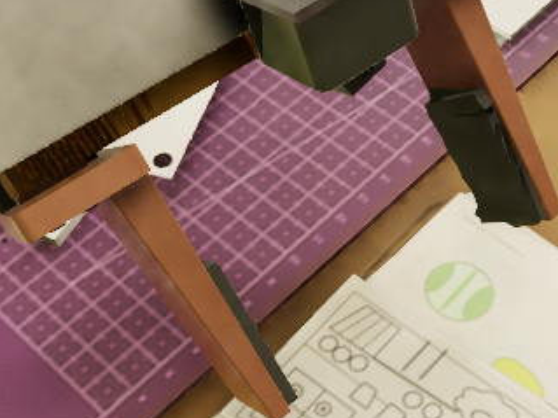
Of pixel (69, 369) and pixel (280, 79), the more remote from the camera is pixel (280, 79).
Along the camera's viewing axis, pixel (25, 179) is 7.9 inches out.
From the camera's viewpoint, the closer of pixel (140, 209) and pixel (116, 371) is pixel (140, 209).
From where the picture was taken, pixel (105, 144) is about 8.1 inches away.
